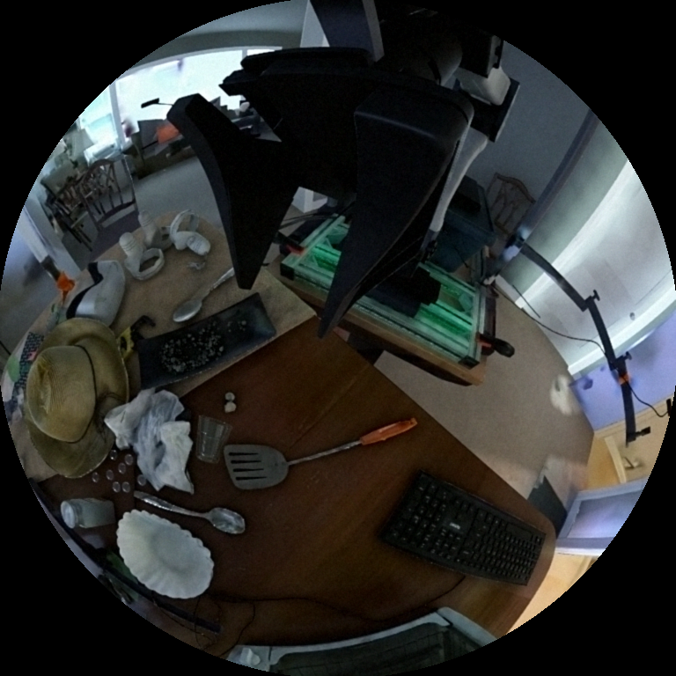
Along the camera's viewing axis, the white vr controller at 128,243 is 342 mm out.
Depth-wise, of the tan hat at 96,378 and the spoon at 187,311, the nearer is the tan hat.
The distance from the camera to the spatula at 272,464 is 300 mm.
